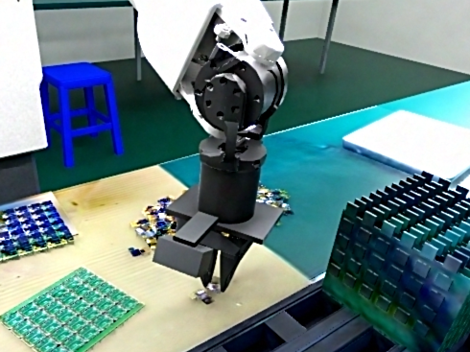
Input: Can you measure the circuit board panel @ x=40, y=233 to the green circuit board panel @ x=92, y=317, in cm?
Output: That's roughly 17.1 centimeters.
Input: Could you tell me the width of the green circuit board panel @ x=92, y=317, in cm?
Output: The green circuit board panel @ x=92, y=317: about 11.2 centimeters.
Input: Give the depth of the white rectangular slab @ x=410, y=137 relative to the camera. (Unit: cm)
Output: 93.8 centimeters.
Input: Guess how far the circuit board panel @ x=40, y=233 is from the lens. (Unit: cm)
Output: It's roughly 56.9 centimeters from the lens.
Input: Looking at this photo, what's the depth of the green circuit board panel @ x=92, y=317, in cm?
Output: Somewhere near 45.6 centimeters.
